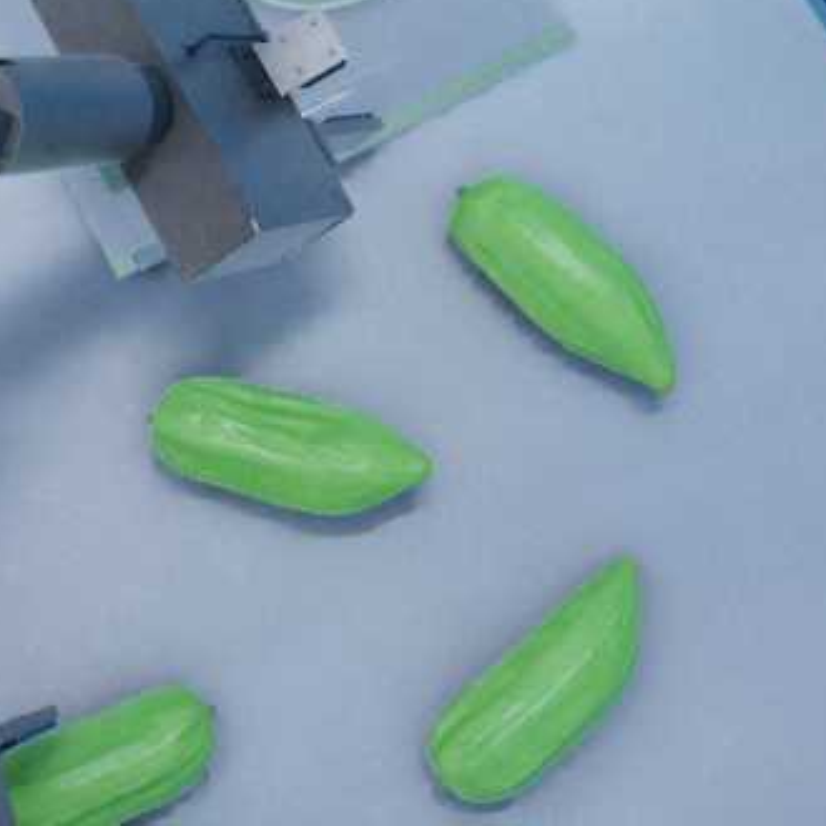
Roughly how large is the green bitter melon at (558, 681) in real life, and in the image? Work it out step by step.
Real size ≈ 12.1 cm
Endpoints: (440, 788), (639, 610)
Size in the image = √((639 - 440)² + (788 - 610)²) = 267 px
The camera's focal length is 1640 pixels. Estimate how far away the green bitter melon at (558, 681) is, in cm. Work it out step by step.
Distance from the camera = focal length × real size / size in the image = 1640 × 12.1 / 267 = 74.3 cm
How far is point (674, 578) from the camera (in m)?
0.786
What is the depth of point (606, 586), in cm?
75.5
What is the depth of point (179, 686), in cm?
75.9
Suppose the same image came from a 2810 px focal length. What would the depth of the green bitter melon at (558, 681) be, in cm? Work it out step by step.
Distance from the camera = focal length × real size / size in the image = 2810 × 12.1 / 267 = 127.3 cm
